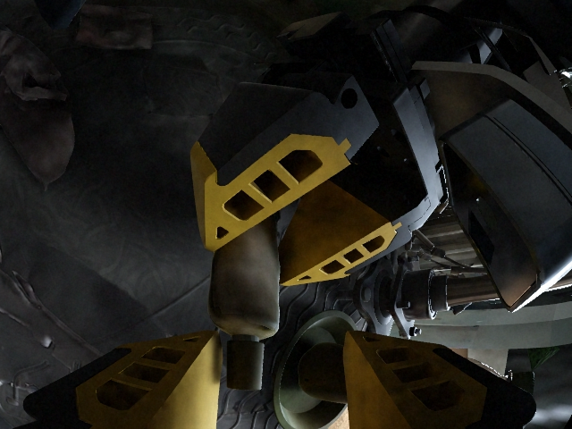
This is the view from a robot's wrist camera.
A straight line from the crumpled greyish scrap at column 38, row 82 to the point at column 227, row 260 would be 167 mm long.
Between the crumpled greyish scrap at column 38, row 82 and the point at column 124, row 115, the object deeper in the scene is the point at column 124, row 115.
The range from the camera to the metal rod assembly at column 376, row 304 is 269 mm.
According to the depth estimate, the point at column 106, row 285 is 127 mm from the camera.
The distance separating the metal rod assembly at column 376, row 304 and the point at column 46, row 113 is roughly 350 mm.
